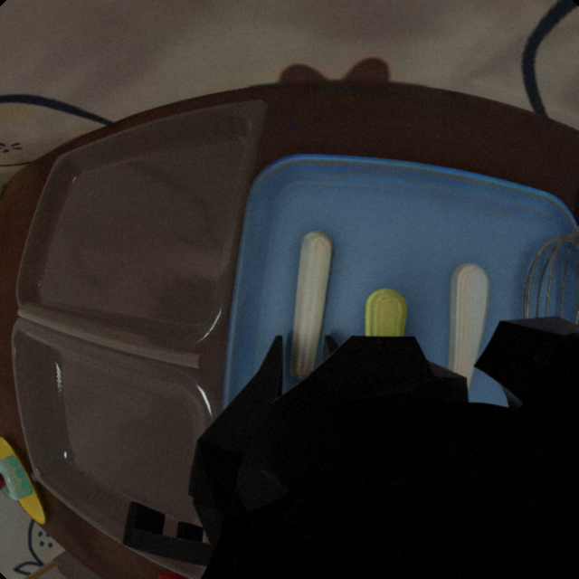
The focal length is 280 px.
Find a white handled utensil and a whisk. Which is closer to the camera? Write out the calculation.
White handled utensil: at (308, 289), depth ≈ 14.6 cm
Whisk: at (570, 236), depth ≈ 9.5 cm
Compare the depths: 9.5 < 14.6
Answer: whisk
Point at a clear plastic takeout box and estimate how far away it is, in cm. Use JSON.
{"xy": [115, 246], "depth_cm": 17.6}
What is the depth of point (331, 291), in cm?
15.2
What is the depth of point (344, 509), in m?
0.020
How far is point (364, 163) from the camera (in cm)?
14.1
